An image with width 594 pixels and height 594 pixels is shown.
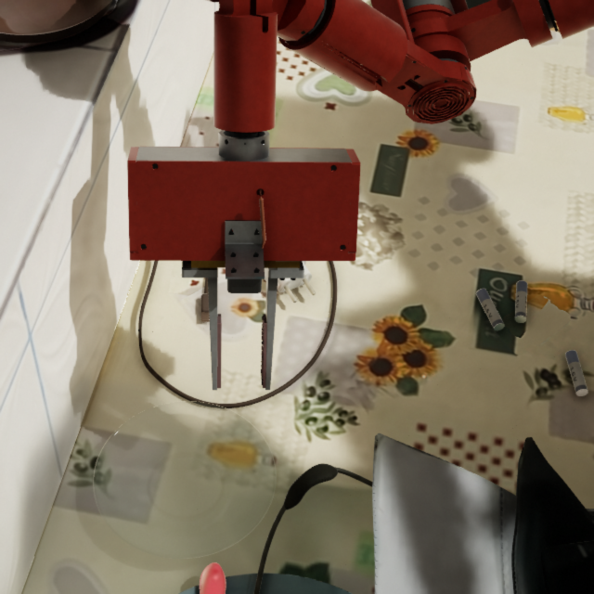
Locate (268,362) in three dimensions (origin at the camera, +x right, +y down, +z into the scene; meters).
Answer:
(-0.021, 0.049, 0.888)

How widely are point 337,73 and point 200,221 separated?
0.176 m

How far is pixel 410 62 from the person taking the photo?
0.942 meters

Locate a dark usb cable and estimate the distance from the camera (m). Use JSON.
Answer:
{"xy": [324, 471], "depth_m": 0.924}

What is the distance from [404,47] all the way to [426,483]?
0.345 metres

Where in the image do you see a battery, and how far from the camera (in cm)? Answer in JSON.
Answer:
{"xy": [494, 312], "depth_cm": 104.8}

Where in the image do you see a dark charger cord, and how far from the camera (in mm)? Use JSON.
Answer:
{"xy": [332, 271], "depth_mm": 1082}

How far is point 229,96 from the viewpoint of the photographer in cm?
80.5

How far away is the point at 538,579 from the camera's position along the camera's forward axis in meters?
0.802

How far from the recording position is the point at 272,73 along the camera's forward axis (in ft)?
2.654

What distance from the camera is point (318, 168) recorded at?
2.708 feet

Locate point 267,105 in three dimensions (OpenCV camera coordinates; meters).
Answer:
(-0.020, -0.133, 0.813)

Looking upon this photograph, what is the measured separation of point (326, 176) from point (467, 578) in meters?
0.290

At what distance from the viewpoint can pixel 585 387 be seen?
99.8 cm

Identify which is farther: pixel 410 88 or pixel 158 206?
pixel 410 88

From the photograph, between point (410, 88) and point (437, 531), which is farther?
point (410, 88)

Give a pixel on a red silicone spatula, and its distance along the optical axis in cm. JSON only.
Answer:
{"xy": [214, 586], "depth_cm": 85.5}

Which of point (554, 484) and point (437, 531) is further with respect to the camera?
point (554, 484)

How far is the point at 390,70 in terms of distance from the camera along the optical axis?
3.015 feet

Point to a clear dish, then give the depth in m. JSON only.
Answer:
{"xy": [141, 477], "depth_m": 0.931}

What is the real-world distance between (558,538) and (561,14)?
426 mm

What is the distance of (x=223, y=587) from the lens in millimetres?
857
